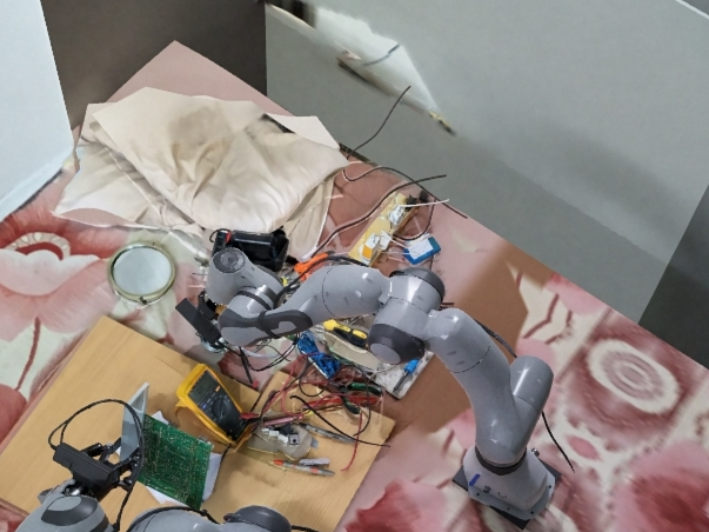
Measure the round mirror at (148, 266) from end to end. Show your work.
Physical size ≈ 16.2 cm
Opposite edges: (120, 295), (164, 251)
Size in the image = √((164 - 120)² + (295 - 251)²) = 62 px
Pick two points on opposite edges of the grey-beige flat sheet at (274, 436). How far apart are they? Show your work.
Physical size ≈ 13.3 cm
Opposite edges: (257, 426), (304, 455)
Size in the image = √((304 - 257)² + (455 - 426)²) = 55 px
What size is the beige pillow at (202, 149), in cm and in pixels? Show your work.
Physical size ≈ 56.6 cm
Opposite edges: (117, 102), (299, 204)
Size in the image = √((299 - 117)² + (204 - 102)²) = 209 px
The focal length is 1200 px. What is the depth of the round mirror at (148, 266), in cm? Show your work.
Depth = focal length · physical size / size in the image = 1200 · 16.2 / 62 = 313.5 cm
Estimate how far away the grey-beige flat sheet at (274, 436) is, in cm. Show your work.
Depth = focal length · physical size / size in the image = 1200 · 13.3 / 55 = 290.2 cm
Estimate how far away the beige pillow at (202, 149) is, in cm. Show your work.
Depth = focal length · physical size / size in the image = 1200 · 56.6 / 209 = 325.0 cm
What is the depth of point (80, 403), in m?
2.836
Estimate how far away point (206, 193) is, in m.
3.082
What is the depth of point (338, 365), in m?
2.950
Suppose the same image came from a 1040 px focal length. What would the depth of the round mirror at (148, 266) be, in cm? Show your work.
Depth = focal length · physical size / size in the image = 1040 · 16.2 / 62 = 271.7 cm
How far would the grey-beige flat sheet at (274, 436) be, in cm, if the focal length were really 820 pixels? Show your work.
Depth = focal length · physical size / size in the image = 820 · 13.3 / 55 = 198.3 cm
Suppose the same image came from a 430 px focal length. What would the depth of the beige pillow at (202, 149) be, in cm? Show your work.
Depth = focal length · physical size / size in the image = 430 · 56.6 / 209 = 116.4 cm
